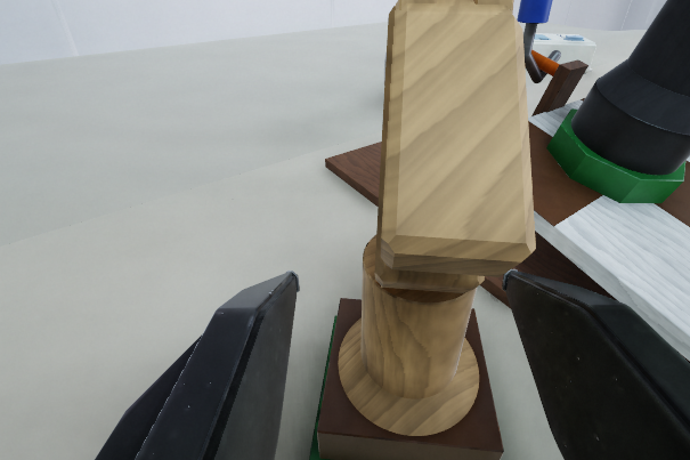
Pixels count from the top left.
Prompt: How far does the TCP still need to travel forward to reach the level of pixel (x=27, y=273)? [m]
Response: Roughly 0.060 meters ahead of the tips.

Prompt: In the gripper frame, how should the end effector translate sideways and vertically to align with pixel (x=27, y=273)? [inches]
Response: The sideways and vertical offset from the gripper's axis to pixel (x=27, y=273) is 5.9 inches to the left and 1.5 inches down.

